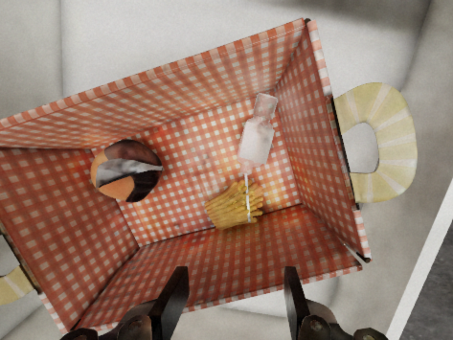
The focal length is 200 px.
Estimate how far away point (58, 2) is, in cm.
20.5
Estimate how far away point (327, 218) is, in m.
0.193
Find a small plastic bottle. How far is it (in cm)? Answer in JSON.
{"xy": [252, 140], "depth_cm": 20.7}
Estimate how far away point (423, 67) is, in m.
0.197
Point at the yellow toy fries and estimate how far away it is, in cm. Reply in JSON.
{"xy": [223, 214], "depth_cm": 22.6}
